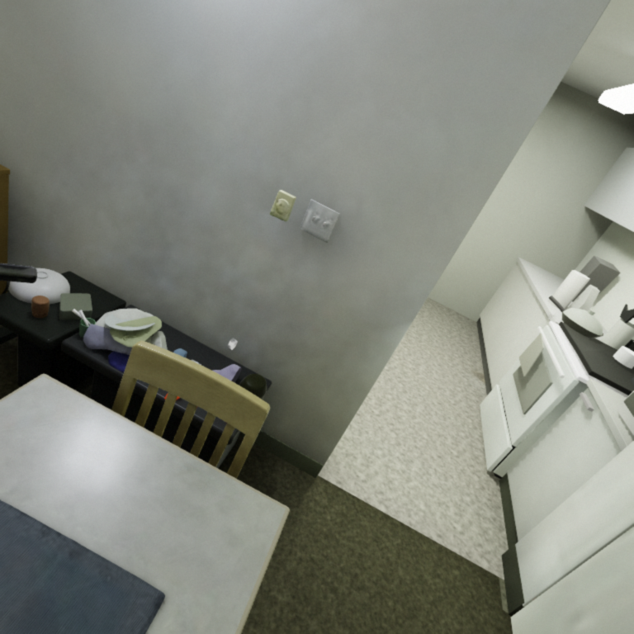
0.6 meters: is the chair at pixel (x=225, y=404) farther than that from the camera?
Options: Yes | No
Yes
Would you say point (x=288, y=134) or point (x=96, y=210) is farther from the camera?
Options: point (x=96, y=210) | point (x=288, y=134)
point (x=96, y=210)
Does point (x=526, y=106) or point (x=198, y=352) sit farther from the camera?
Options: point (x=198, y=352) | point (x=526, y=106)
point (x=198, y=352)
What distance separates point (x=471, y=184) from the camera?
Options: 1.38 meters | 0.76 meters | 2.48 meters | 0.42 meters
1.38 meters
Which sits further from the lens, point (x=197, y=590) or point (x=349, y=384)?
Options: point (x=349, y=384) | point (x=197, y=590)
point (x=349, y=384)
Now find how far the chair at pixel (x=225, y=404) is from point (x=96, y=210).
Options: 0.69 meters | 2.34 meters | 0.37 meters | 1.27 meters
1.27 meters
